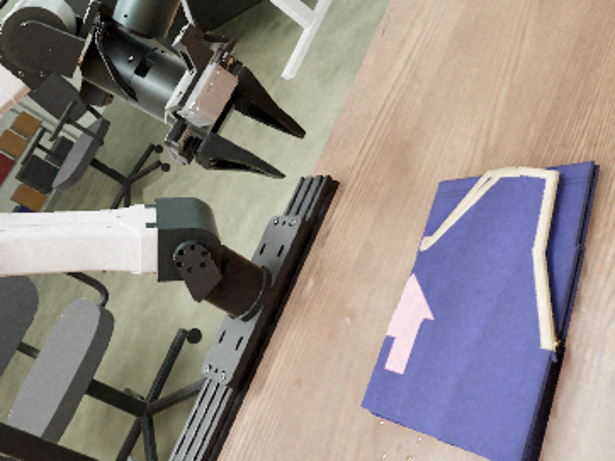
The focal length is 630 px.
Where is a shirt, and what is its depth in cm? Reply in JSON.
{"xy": [481, 388], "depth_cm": 42.6}
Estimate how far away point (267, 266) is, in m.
0.717
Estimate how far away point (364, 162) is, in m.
0.728
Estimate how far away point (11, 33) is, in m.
0.522
